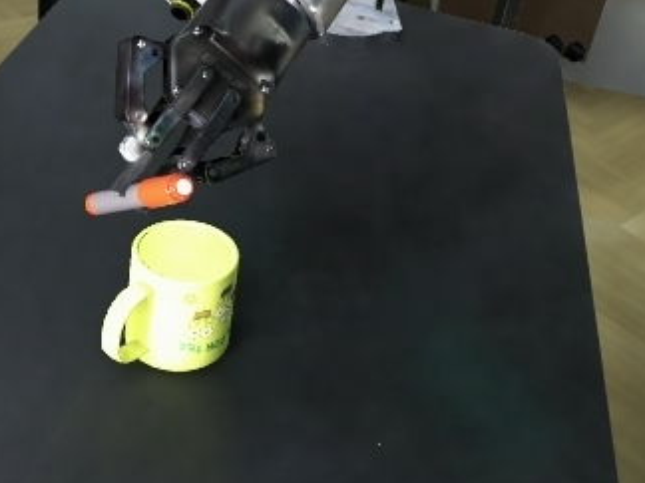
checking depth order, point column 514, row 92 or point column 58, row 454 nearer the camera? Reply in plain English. Looks like point column 58, row 454.
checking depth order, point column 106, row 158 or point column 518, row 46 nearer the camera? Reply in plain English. Looks like point column 106, row 158.
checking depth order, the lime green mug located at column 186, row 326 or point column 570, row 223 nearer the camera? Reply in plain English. Looks like the lime green mug located at column 186, row 326.
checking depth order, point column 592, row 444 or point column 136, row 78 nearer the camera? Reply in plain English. Looks like point column 136, row 78.
